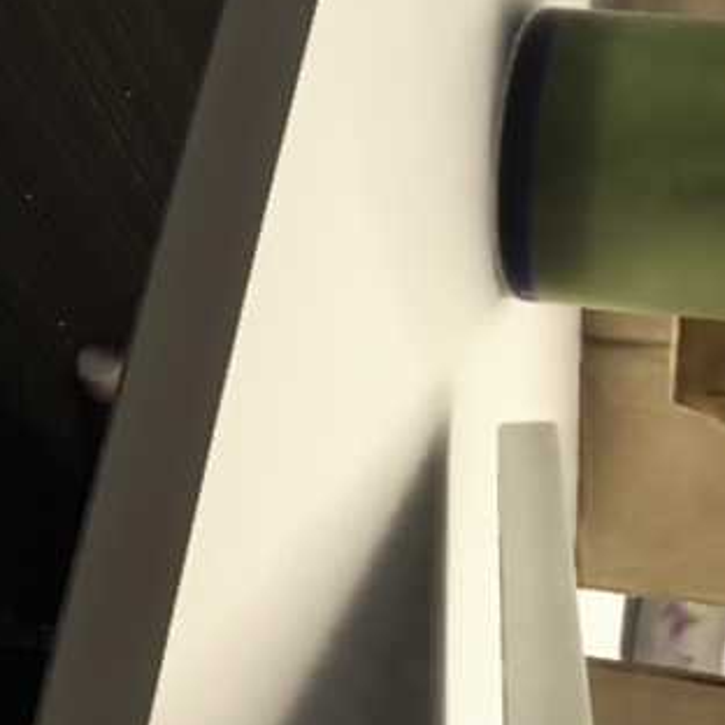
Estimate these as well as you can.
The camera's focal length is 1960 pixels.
Camera distance of the spot at 300,194? No need to be exact. Answer: approx. 21 centimetres
Camera distance of the spot at 17,180? No need to be exact. Answer: approx. 204 centimetres
Camera distance of the spot at 238,242? No need to be exact. Answer: approx. 19 centimetres
